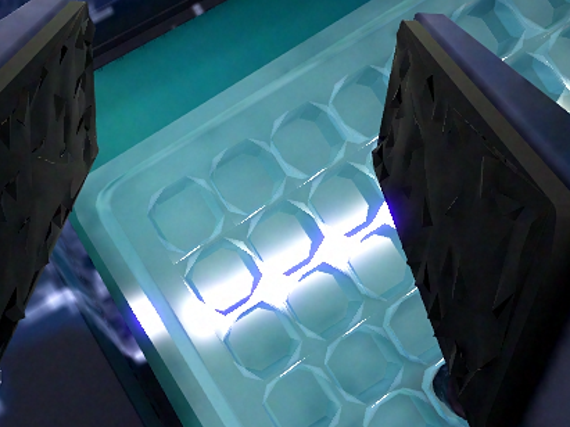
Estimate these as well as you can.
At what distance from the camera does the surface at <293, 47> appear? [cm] ~18.5 centimeters.
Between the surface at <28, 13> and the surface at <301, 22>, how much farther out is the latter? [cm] ~11.2 centimeters.
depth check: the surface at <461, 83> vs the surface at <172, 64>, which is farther The surface at <172, 64>.
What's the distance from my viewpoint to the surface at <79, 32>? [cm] ~7.9 centimeters.
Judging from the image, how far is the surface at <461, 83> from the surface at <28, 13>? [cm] ~4.9 centimeters.
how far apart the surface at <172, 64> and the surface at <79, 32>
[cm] ~10.4 centimeters.
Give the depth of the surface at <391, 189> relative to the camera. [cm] ~8.5 centimeters.
